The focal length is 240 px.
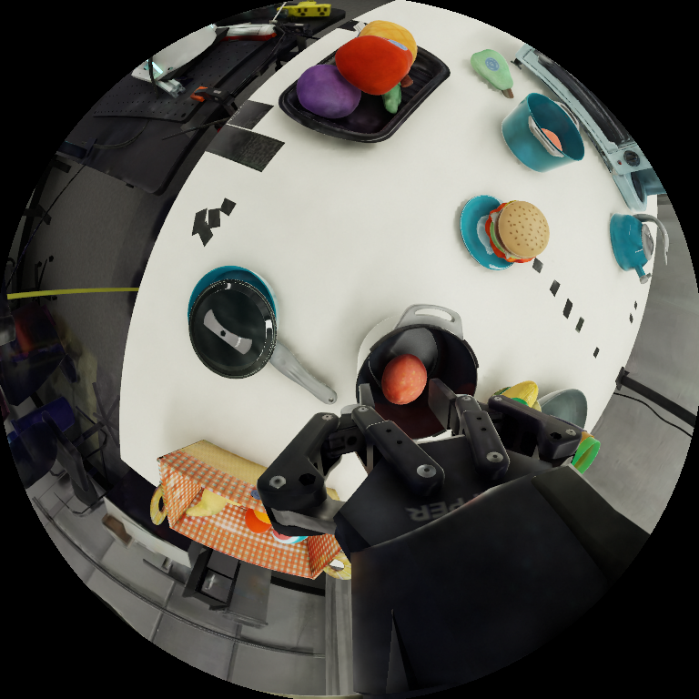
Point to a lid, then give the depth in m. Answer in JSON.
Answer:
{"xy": [223, 347], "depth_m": 0.243}

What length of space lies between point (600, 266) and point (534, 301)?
21.5 cm

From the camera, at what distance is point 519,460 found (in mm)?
70

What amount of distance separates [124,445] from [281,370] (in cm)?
43.3

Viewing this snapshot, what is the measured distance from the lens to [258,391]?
29.6 centimetres

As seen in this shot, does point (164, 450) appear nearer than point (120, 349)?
Yes

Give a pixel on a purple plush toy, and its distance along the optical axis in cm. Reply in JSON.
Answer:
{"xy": [333, 99], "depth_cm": 16.4}

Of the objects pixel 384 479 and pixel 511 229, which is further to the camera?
pixel 511 229

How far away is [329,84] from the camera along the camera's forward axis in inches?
5.85

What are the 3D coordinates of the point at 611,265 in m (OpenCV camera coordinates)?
(0.514, -0.165, 0.256)

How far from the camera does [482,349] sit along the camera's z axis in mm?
290

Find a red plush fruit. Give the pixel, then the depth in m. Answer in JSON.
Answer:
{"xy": [365, 76], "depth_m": 0.131}

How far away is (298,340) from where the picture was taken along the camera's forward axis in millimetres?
280

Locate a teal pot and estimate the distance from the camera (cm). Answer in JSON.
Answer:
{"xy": [543, 155], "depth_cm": 17.2}

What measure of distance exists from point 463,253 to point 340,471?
0.341m

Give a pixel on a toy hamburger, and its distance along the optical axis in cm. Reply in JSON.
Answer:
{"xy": [521, 238], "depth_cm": 19.4}

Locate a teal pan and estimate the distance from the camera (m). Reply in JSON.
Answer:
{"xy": [300, 378], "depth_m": 0.264}

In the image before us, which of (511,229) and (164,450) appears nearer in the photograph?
(511,229)

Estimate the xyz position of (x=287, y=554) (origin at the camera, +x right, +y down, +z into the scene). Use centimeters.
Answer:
(-10.8, 35.5, 30.7)

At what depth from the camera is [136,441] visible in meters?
0.319

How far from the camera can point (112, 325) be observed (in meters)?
1.010

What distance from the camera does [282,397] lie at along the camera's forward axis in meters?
0.298

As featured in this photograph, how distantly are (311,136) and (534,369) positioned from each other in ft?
1.483
